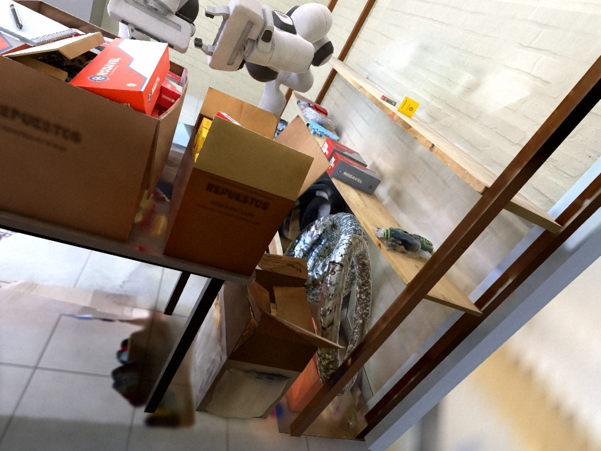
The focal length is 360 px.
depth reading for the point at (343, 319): 202 centimetres
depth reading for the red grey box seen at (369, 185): 191 centimetres
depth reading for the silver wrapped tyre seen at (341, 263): 135 centimetres
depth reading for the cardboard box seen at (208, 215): 79 centimetres
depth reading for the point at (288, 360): 127 centimetres
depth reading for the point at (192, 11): 105 centimetres
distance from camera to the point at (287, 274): 150 centimetres
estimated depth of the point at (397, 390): 142 centimetres
